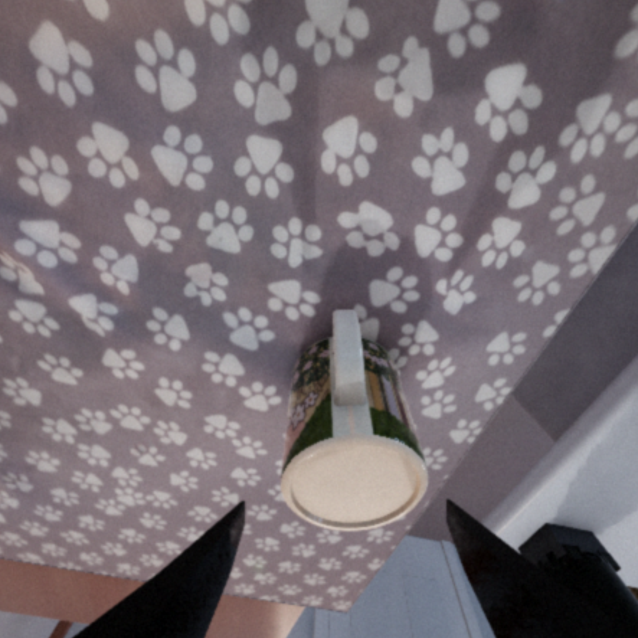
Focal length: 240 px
1. If I drew a straight line from point x=438, y=18 to the coffee cup @ x=349, y=470, how long would it be in centimetres?
21.6
2. what is distance between point x=415, y=101 and point x=244, y=455
Use centimetres.
29.5
3. depth from camera for the coffee cup @ x=349, y=470
Use centimetres.
11.2
4. What's the z-distance of point x=496, y=565 from the camera in centimetres?
7.5
5. Say the depth of point x=438, y=18. Use centimetres.
10.4
6. How far away from the viewer does point x=200, y=219 sit in centimetres?
15.4
7. So how far is point x=496, y=565 from point x=614, y=383 in centimetres?
21.3
